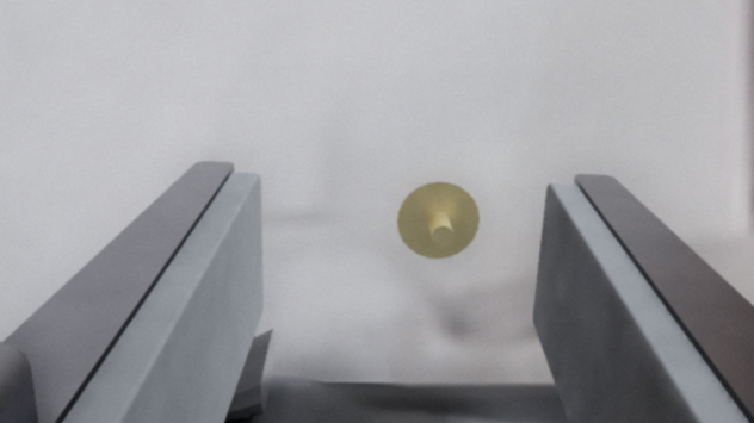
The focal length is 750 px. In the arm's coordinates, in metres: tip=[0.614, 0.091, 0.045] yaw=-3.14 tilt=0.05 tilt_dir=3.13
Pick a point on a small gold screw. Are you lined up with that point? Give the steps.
Small gold screw: pixel (426, 228)
Going straight down, the gripper lands at: (390, 180)
Gap right in the picture ≈ 0.005 m
Gap up in the picture ≈ -0.007 m
Picture right, in the arm's axes = (cos(yaw), sin(yaw)) = (cos(-3.14), sin(-3.14)) = (-1.000, -0.002)
Picture up, in the arm's axes = (-sin(yaw), cos(yaw)) = (0.002, -1.000)
Move = gap right × picture right + gap up × picture up = 0.005 × (-1.000, -0.002) + (-0.007) × (0.002, -1.000) = (-0.005, 0.007) m
New position = tip + move = (0.614, 0.091) + (-0.005, 0.007) = (0.609, 0.098) m
Length of the move = √((-0.005)² + 0.007²) = 0.009 m
Lined up (within 0.02 m)? 0.009 < 0.02, so yes
